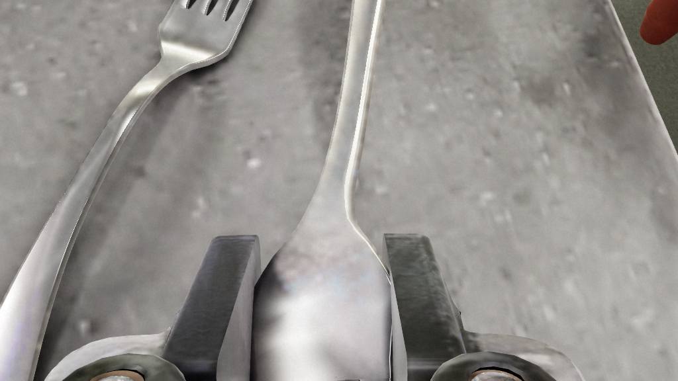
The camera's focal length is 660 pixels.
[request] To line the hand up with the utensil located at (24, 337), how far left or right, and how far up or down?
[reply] Left by 2.8 inches / down by 1.3 inches.
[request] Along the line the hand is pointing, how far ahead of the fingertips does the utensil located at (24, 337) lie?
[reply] 1.6 inches.
